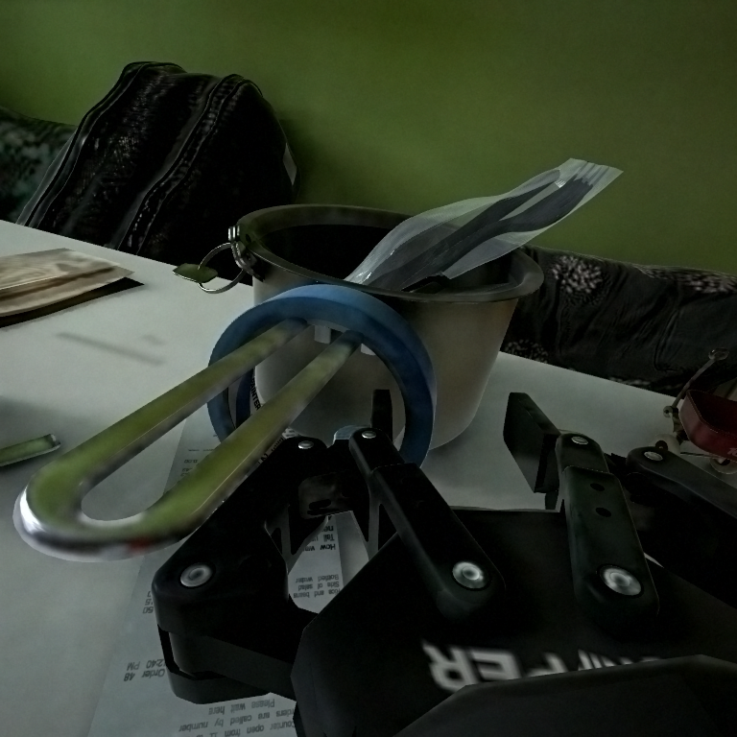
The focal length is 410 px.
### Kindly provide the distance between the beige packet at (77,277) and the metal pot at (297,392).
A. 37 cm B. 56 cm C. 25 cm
A

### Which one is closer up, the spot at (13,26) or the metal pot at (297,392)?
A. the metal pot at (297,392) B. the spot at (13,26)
A

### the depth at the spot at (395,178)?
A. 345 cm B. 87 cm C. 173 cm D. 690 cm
B

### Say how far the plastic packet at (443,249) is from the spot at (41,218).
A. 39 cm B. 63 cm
B

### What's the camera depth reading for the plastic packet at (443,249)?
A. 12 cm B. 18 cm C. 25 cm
C

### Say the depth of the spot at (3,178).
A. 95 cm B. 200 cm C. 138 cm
A

